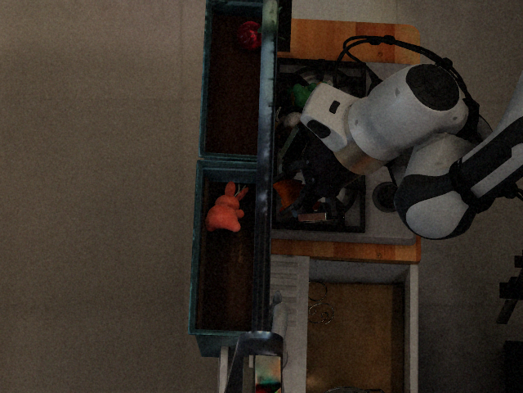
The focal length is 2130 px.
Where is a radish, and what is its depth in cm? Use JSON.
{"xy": [246, 41], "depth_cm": 306.1}
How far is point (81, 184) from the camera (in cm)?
377.3
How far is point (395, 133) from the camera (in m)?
2.652
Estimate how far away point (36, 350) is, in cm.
363.6
